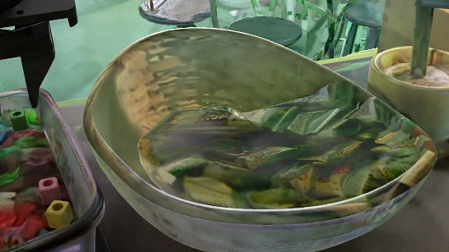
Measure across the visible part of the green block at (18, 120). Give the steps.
Physical size ≈ 1.5 cm
Endpoints: (16, 110), (21, 130)
Apparent size = √((21 - 16)² + (130 - 110)²) = 21 px
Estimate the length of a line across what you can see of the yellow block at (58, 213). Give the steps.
Physical size ≈ 1.3 cm
Endpoints: (47, 216), (71, 210)
Apparent size = √((71 - 47)² + (216 - 210)²) = 25 px
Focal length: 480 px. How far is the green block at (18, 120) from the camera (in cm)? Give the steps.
Distance from the camera = focal length × physical size / apparent size = 480 × 1.5 / 21 = 34.3 cm
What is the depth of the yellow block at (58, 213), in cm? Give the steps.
Distance from the camera = focal length × physical size / apparent size = 480 × 1.3 / 25 = 25.0 cm
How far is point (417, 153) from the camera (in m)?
0.278
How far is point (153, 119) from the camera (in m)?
0.427
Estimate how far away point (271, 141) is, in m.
0.317
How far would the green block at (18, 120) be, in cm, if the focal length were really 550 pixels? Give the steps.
Distance from the camera = focal length × physical size / apparent size = 550 × 1.5 / 21 = 39.3 cm
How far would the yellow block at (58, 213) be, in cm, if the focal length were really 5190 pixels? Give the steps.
Distance from the camera = focal length × physical size / apparent size = 5190 × 1.3 / 25 = 269.9 cm
